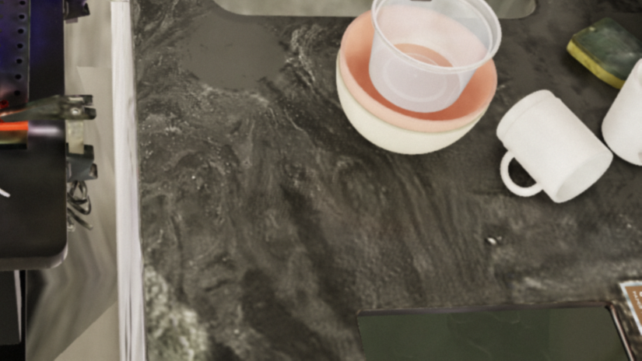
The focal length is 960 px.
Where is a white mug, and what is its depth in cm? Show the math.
Location: (558, 162)
Endpoints: (505, 114), (582, 192)
Apparent span = √((582 − 505)² + (192 − 114)²) = 110 px
Physical span ≈ 10.8 cm
Distance from the camera = focal length × physical span ÷ apparent span = 960 × 10.8 ÷ 110 = 94.3 cm
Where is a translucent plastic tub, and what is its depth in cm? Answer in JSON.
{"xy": [415, 35], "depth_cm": 93.5}
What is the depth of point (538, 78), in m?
1.034
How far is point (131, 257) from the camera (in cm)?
127.9
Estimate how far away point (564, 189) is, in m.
0.933
